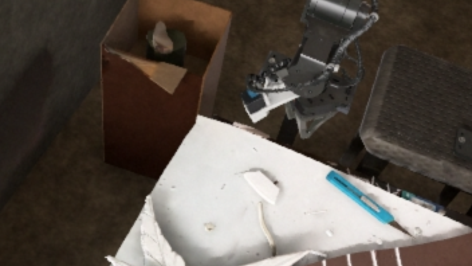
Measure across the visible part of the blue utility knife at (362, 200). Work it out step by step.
Actual size ≈ 18.5 cm
Edge pixels: (328, 174), (409, 236)
Apparent size = sqrt((409 - 328)^2 + (236 - 174)^2) = 102 px
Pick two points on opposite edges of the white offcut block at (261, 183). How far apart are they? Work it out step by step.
Actual size ≈ 7.0 cm
Edge pixels: (249, 172), (276, 198)
Apparent size = sqrt((276 - 249)^2 + (198 - 172)^2) = 37 px
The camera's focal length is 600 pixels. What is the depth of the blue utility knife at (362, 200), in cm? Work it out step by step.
Depth = focal length * actual size / apparent size = 600 * 18.5 / 102 = 108.8 cm
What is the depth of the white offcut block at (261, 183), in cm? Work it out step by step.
Depth = focal length * actual size / apparent size = 600 * 7.0 / 37 = 113.5 cm
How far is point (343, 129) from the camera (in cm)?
194.0
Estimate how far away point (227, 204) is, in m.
1.095
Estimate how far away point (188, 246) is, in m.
1.032
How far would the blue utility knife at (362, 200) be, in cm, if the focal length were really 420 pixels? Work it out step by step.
Depth = focal length * actual size / apparent size = 420 * 18.5 / 102 = 76.2 cm
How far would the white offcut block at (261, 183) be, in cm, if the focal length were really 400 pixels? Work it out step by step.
Depth = focal length * actual size / apparent size = 400 * 7.0 / 37 = 75.7 cm
